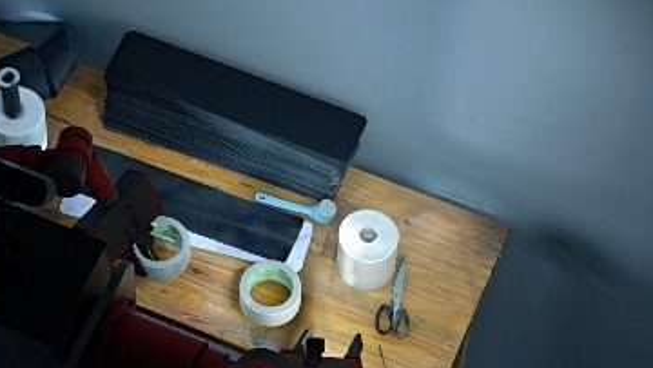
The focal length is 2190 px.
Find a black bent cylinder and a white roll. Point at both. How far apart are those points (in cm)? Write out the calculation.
Black bent cylinder: at (64, 62), depth: about 399.1 cm
White roll: at (367, 245), depth: about 374.4 cm
Difference in the image plane: about 61.8 cm
Depth difference = 399.1 - 374.4 = 24.7 cm
Distance = sqrt(difference in the image plane^2 + depth difference^2) = sqrt(61.8^2 + 24.7^2) = 66.6 cm
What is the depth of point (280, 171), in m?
3.89
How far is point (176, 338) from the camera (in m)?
3.17
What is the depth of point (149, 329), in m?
3.17
